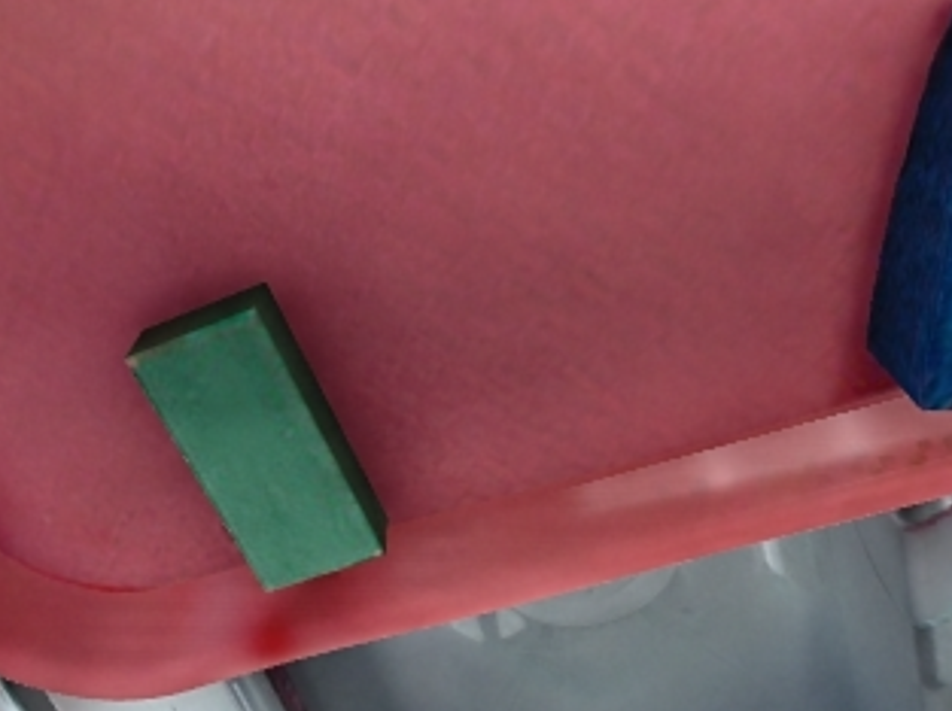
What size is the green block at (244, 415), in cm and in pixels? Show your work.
Actual span ~ 6.3 cm
Edges: (190, 310), (326, 574)
Span in the image = sqrt((326 - 190)**2 + (574 - 310)**2) = 297 px
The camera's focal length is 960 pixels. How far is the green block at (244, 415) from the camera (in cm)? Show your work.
Distance = focal length * actual span / span in the image = 960 * 6.3 / 297 = 20.4 cm
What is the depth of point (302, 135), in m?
0.177
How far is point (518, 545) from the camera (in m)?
0.206
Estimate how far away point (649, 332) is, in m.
0.191
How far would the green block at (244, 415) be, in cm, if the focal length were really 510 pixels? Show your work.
Distance = focal length * actual span / span in the image = 510 * 6.3 / 297 = 10.8 cm
